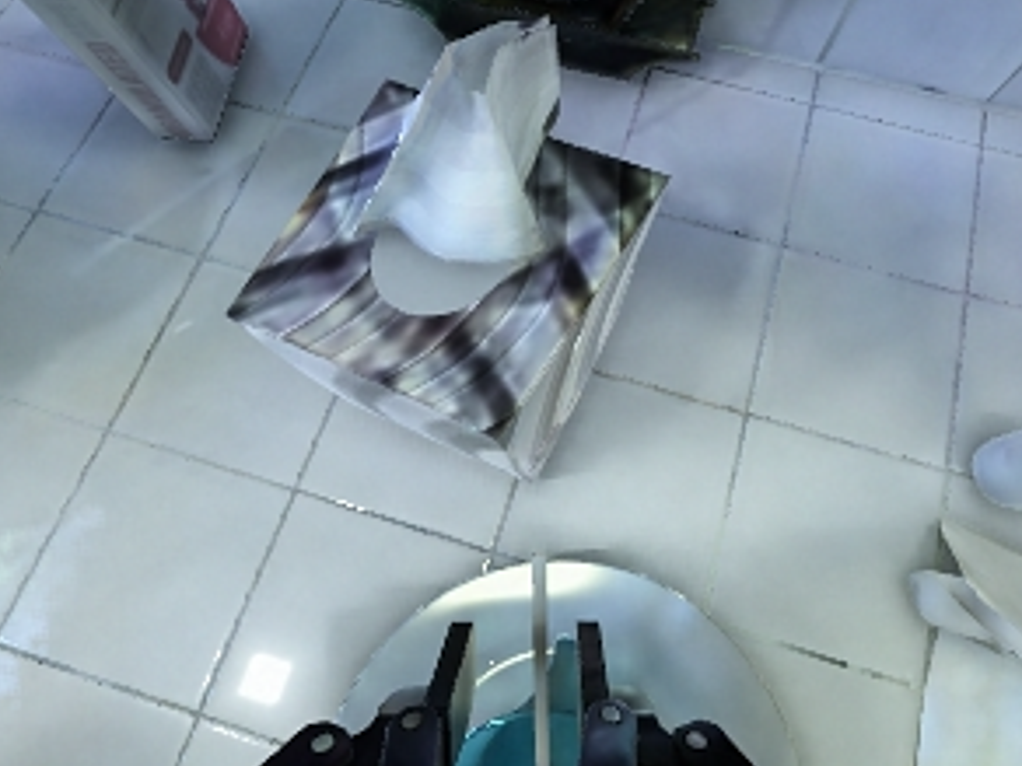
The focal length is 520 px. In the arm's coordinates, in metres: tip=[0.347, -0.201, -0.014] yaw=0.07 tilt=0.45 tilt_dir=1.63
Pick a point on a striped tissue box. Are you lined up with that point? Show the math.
Striped tissue box: at (432, 351)
Spot straight below the gripper: (537, 613)
Offset right in the image ~ -0.029 m
Offset up in the image ~ 0.090 m
Image right, in the arm's axes = (cos(yaw), sin(yaw)) = (cos(0.07), sin(0.07)) = (0.998, 0.070)
Image up, in the arm's axes = (-sin(yaw), cos(yaw)) = (-0.070, 0.998)
Move = offset right * image right + offset up * image up = -0.029 * (0.998, 0.070) + 0.090 * (-0.070, 0.998) = (-0.035, 0.088) m
Goal = tip + move = (0.347, -0.201) + (-0.035, 0.088) = (0.312, -0.113) m
Length of the move = sqrt((-0.035)**2 + 0.088**2) = 0.095 m
Lined up (within 0.02 m)? 0.095 >= 0.02, so no
